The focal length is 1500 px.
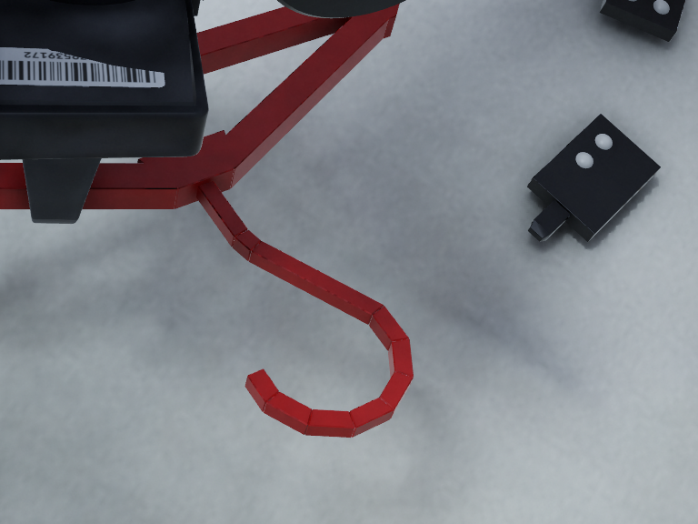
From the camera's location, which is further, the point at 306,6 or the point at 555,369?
the point at 555,369

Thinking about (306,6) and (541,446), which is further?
(541,446)

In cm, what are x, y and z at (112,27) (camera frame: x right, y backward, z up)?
(-5.0, -31.9, 5.0)

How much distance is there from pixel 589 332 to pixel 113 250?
0.557ft

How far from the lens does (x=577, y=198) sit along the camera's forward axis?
53.9 centimetres

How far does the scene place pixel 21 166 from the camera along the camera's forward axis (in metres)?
0.400

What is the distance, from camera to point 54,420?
474 mm

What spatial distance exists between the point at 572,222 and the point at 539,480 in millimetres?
96

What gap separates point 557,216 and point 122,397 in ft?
0.549

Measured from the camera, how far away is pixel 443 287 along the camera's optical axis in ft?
1.736

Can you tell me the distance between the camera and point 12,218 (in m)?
0.501

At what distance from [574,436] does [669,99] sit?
5.90 inches

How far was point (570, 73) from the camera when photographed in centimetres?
58.2

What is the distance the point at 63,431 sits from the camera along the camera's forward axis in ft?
1.553

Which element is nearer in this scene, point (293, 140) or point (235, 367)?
point (235, 367)

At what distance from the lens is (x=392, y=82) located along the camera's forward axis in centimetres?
56.2

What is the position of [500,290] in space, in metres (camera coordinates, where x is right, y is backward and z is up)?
(0.054, -0.533, -0.010)

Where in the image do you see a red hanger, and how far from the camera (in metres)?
[306,81], 0.442 metres
